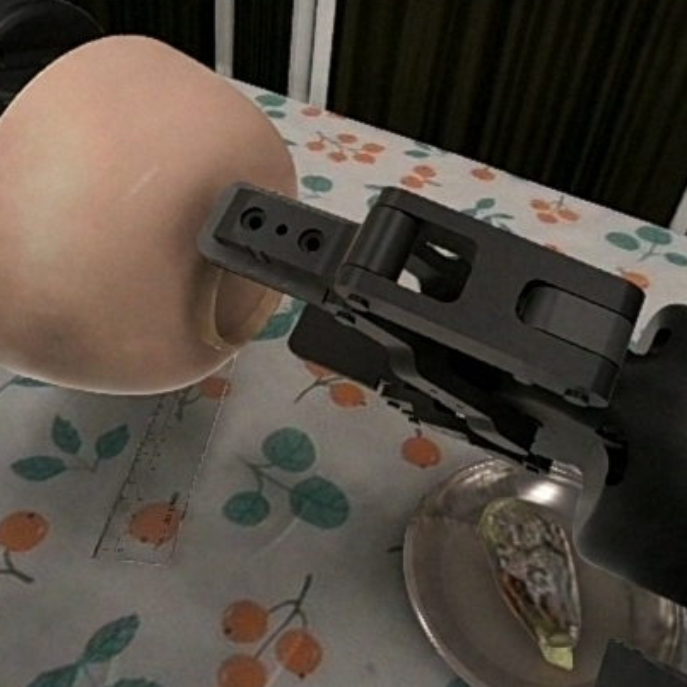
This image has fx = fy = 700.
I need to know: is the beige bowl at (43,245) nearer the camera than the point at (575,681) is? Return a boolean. true
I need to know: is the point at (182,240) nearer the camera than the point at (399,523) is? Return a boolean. true
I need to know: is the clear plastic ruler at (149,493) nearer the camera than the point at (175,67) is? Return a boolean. false
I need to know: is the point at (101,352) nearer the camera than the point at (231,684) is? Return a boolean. true
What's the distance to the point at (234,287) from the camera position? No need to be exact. roughly 23 centimeters
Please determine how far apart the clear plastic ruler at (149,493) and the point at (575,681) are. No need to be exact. roughly 23 centimeters
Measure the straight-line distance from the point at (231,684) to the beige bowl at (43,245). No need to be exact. roughly 22 centimeters
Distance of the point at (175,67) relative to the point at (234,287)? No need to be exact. roughly 7 centimeters
